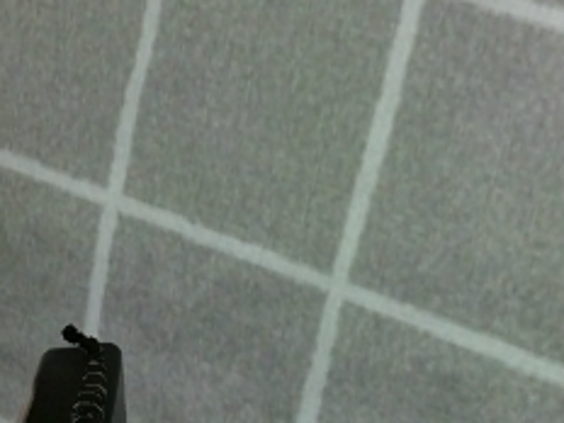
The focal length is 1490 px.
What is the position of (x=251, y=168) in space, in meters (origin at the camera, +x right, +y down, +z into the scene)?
(-0.005, -0.006, 0.222)

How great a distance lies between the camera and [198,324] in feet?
0.762

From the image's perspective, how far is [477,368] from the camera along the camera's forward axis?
0.214m

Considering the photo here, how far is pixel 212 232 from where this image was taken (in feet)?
0.746

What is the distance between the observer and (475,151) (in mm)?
207

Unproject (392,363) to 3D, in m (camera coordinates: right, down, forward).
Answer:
(0.016, 0.022, 0.220)

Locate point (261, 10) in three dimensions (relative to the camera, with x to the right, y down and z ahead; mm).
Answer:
(-3, -29, 216)

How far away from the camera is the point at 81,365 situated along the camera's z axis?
0.363 ft

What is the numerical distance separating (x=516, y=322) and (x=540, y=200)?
0.018 metres

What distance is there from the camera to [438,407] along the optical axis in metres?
0.218

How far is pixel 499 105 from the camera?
8.04 inches

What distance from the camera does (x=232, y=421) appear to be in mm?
235

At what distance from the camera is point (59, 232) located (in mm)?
239
